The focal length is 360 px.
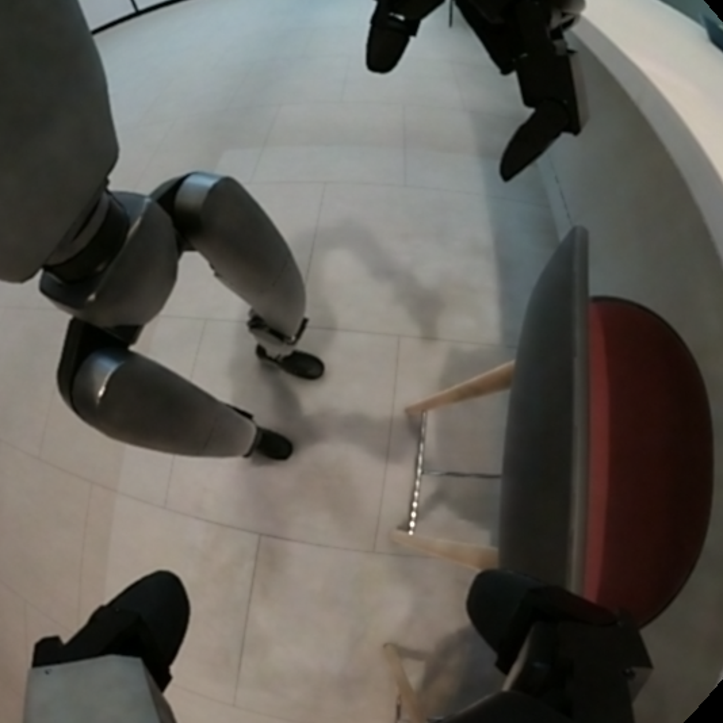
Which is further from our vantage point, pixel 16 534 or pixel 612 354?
pixel 16 534

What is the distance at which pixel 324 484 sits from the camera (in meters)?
0.910

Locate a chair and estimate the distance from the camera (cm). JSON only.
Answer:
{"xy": [593, 465], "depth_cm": 33.3}

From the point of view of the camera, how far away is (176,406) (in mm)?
343

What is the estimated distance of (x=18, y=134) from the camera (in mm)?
100

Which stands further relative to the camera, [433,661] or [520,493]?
[433,661]

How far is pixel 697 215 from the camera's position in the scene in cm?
47.0

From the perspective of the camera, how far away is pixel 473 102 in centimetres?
143.0

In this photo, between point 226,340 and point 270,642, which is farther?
point 226,340

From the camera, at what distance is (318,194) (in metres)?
1.219

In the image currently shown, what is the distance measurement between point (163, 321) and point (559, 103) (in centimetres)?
120.8

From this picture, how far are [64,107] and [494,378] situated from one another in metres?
0.505

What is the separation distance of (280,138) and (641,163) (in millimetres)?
1359

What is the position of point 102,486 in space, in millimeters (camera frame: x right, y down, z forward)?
(-801, 410, 887)

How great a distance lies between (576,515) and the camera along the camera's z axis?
0.466 ft

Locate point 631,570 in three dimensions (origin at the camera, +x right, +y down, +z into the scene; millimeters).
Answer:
(316, 234, 286)

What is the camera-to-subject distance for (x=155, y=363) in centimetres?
32.7

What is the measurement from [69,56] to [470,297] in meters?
1.094
